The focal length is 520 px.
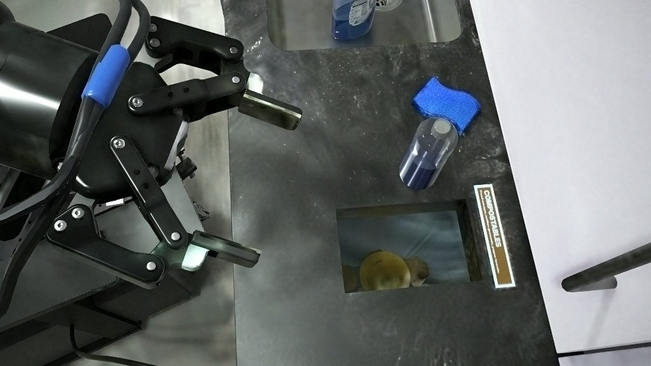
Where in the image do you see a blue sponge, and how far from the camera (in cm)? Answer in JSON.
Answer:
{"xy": [430, 103], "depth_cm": 96.0}

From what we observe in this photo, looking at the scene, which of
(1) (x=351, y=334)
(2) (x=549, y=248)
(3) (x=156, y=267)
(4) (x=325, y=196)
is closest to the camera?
(3) (x=156, y=267)

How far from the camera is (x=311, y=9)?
48.57 inches

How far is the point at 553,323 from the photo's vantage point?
0.38m

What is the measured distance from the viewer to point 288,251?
87.0 centimetres

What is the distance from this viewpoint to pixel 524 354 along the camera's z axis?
82.3cm

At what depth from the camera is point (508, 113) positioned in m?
0.43

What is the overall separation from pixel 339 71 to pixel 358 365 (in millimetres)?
536

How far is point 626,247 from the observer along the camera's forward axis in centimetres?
29.0

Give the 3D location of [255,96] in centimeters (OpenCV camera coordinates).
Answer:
(-4.1, -5.1, 30.9)

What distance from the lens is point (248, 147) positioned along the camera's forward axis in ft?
3.07

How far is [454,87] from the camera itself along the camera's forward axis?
3.281ft

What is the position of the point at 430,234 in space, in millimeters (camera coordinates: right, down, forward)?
(257, 126, 1281)

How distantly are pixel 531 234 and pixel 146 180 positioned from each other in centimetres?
28.9

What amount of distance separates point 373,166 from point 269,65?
0.28 meters

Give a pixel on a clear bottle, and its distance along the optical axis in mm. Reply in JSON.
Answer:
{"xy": [424, 172], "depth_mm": 845}

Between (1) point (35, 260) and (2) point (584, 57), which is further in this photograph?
(1) point (35, 260)

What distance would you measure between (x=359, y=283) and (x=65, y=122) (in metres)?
1.13

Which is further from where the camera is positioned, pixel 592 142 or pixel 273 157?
pixel 273 157
